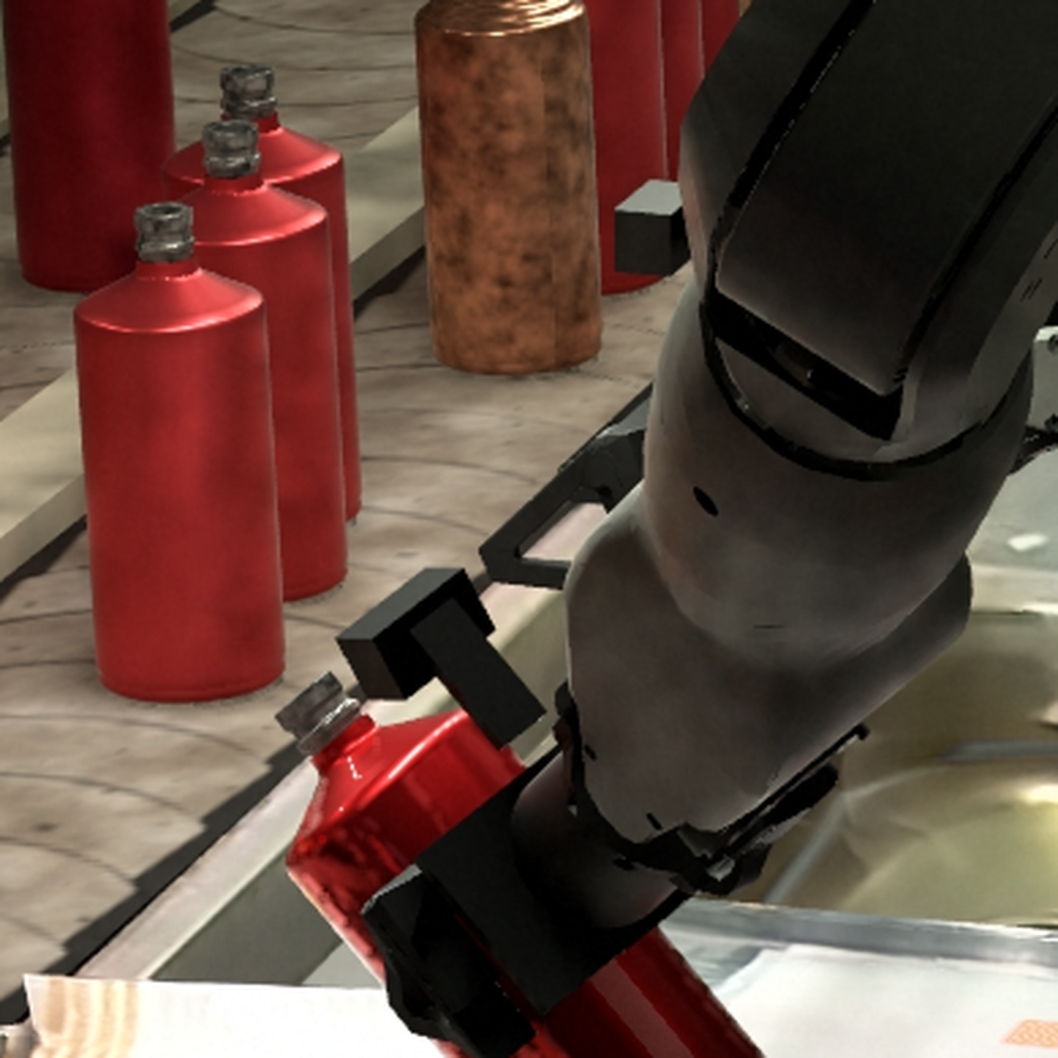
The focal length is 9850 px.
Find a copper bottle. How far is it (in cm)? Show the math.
Location: (512, 216)
Opposite edges: (424, 190), (595, 182)
Apparent size = √((595 - 424)² + (190 - 182)²) = 171 px
Physical size ≈ 7.8 cm
Depth = focal length · physical size / apparent size = 9850 · 7.8 / 171 = 449.3 cm
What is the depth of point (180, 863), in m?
3.885
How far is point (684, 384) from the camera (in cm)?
277.6
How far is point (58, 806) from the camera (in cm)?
396.2
